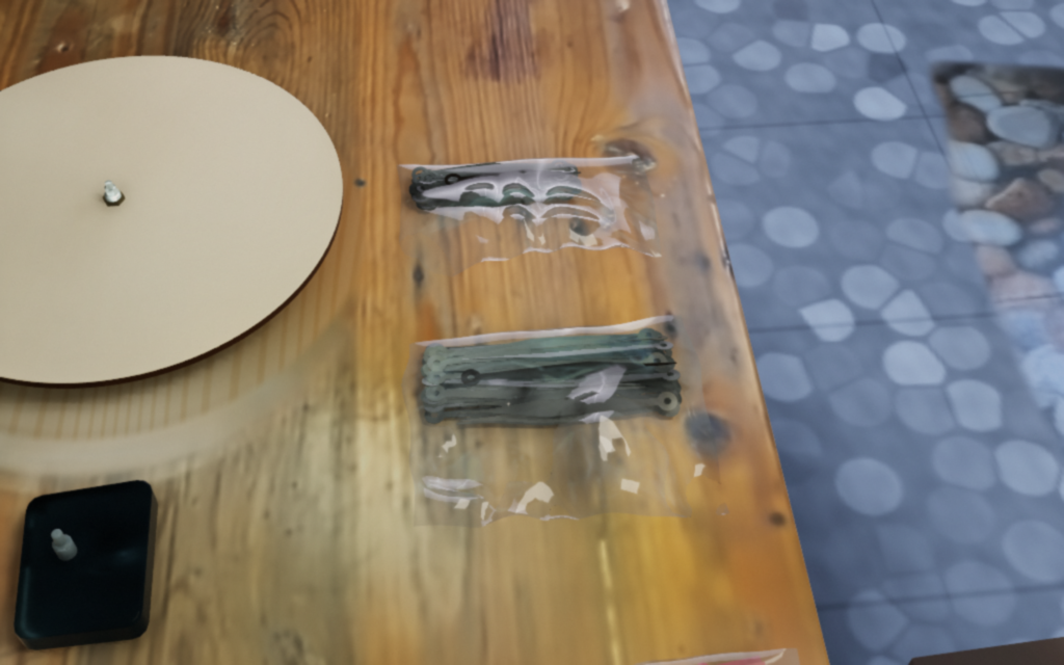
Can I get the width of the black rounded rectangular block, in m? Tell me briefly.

Just about 0.048 metres.

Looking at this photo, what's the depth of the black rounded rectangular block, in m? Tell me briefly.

0.448 metres.

